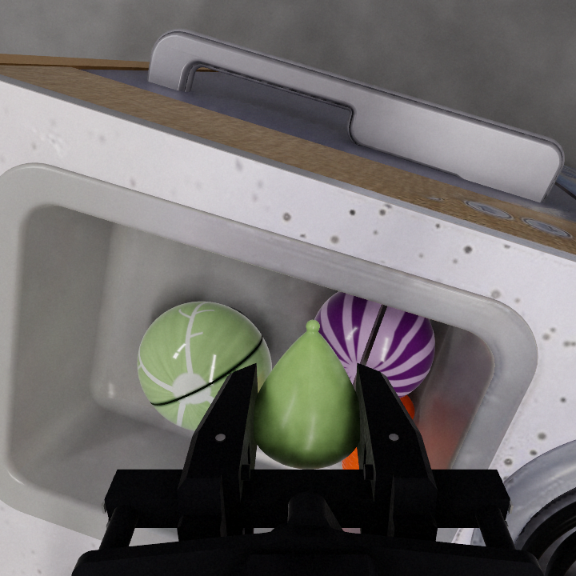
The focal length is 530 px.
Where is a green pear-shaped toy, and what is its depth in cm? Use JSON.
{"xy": [310, 393], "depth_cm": 15.3}
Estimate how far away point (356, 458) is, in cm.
27.9
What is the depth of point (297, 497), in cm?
11.4
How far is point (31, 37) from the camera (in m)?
0.72
